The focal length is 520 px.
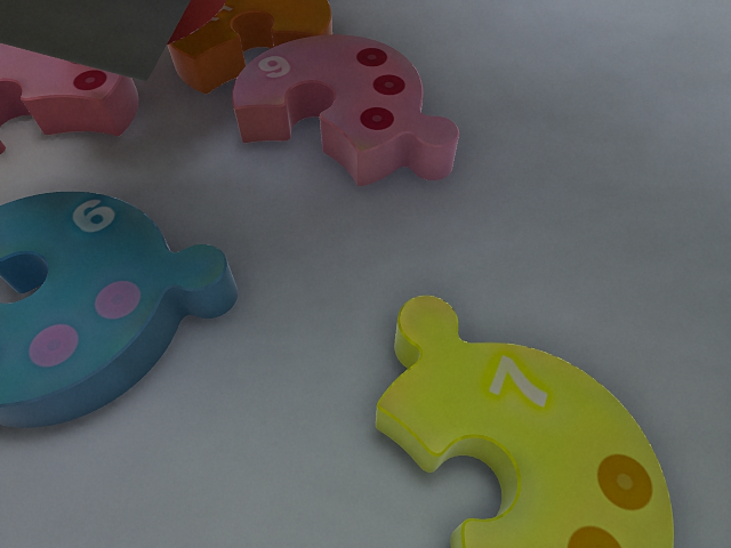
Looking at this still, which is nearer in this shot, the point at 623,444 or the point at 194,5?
the point at 623,444

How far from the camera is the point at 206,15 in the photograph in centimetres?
12.3

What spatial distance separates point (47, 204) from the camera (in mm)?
116

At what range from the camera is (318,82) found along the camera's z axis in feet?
0.461

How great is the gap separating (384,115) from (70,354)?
0.089 meters

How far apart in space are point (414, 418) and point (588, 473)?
0.029 m

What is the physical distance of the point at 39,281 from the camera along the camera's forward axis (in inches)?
4.61

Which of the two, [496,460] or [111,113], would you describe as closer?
[496,460]

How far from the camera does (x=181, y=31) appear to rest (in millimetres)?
120

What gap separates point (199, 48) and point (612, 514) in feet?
0.486

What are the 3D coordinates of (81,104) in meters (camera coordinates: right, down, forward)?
(-0.075, -0.045, 0.138)

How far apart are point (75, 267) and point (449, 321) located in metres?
0.076

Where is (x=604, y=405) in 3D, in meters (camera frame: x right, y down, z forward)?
(0.042, 0.023, 0.091)

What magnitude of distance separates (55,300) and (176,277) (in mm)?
23

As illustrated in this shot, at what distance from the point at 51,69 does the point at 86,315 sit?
8.3 centimetres

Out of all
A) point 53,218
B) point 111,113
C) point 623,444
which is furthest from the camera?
point 111,113

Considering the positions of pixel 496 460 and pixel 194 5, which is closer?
pixel 496 460

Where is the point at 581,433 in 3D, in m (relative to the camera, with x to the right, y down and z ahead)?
(0.037, 0.027, 0.089)

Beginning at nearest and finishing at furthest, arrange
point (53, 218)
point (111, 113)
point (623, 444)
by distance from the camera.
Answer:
point (623, 444), point (53, 218), point (111, 113)

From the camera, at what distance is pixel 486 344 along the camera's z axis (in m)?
0.098

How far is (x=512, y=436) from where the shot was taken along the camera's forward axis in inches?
3.47

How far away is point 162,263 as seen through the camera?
0.107 m

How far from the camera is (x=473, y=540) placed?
0.080 meters
